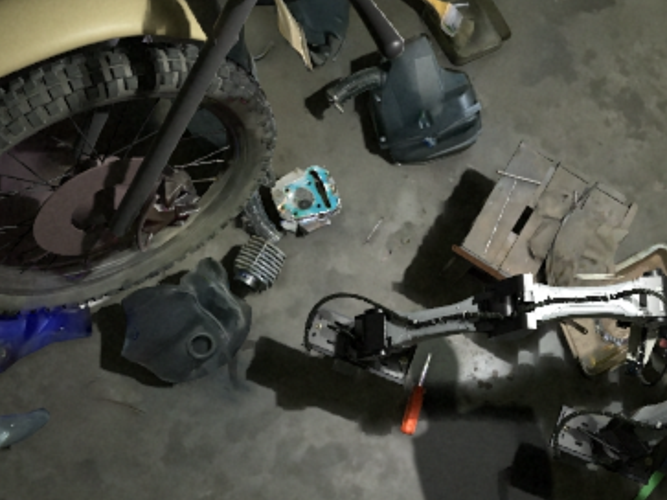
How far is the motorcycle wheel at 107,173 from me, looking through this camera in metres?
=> about 1.96 m
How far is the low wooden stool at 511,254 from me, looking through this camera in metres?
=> about 2.15 m
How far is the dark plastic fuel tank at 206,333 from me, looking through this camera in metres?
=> about 2.26 m
